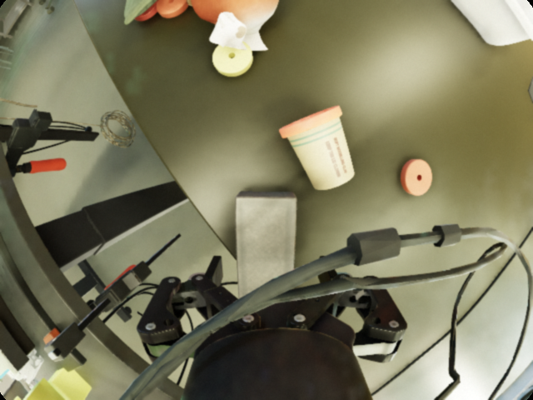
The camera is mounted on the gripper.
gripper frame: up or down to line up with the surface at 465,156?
Move the gripper up.
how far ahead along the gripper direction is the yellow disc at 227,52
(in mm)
Looks like 8 mm.
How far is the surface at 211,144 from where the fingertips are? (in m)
Estimated at 0.120 m.
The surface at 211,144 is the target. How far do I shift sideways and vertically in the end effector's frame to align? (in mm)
You'd move 55 mm left and 105 mm up.
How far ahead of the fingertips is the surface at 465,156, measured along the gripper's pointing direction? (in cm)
About 1.3 cm.
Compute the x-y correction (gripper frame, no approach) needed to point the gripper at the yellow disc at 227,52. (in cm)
You'd move 3.9 cm left and 19.2 cm up.
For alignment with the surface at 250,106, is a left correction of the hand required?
yes
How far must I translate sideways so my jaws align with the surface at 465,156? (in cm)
Something like 23.7 cm right.
